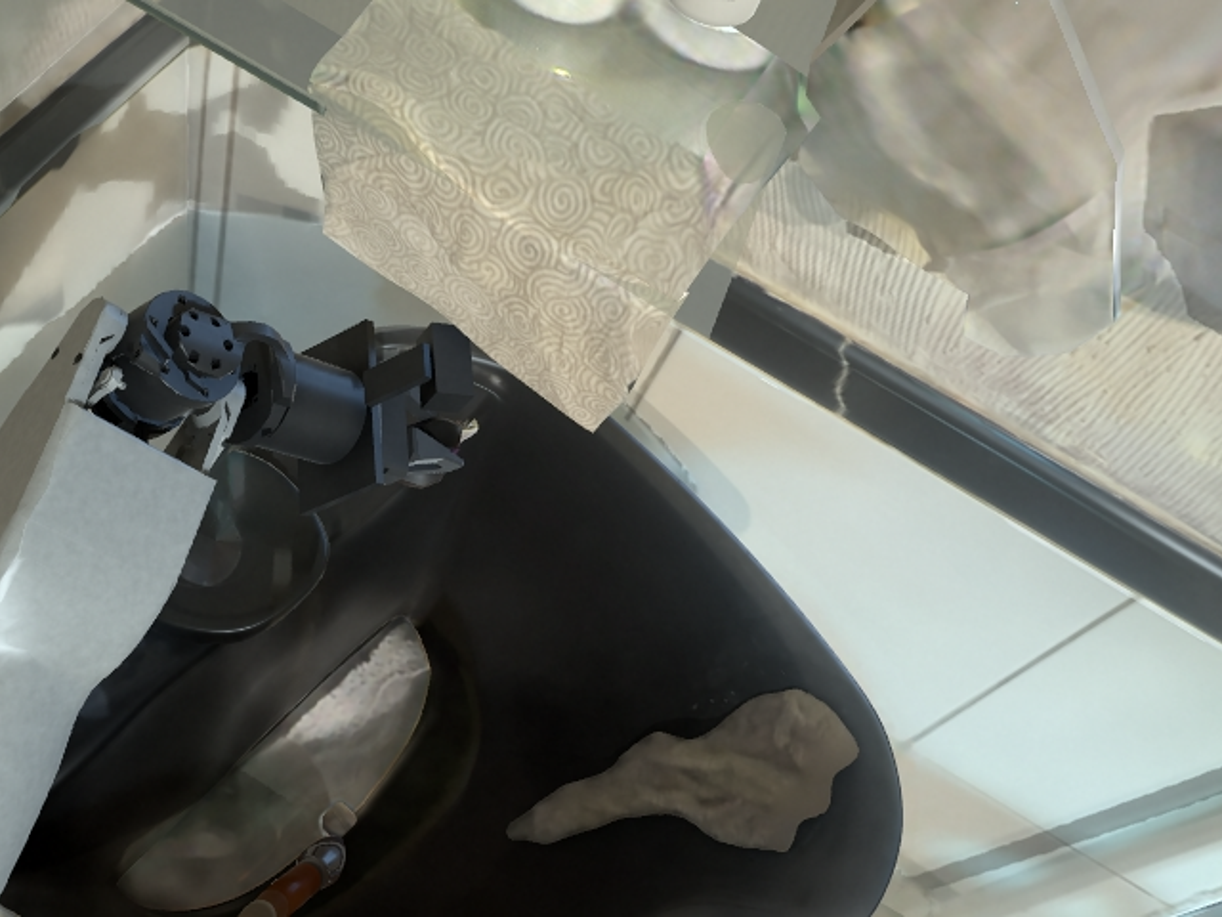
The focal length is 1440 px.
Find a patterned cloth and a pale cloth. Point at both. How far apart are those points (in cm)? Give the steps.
Patterned cloth: at (627, 163), depth ≈ 72.5 cm
Pale cloth: at (976, 132), depth ≈ 74.4 cm
Difference across the image ≈ 18.2 cm
Depth difference = 74.4 − 72.5 = 1.9 cm
Straight-line distance = √(difference across the image² + depth difference²) = √(18.2² + 1.9²) = 18.3 cm
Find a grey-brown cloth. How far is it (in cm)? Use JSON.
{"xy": [772, 736], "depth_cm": 101.1}
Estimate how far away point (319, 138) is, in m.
0.729
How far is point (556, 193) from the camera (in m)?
0.702
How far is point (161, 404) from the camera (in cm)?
73.4
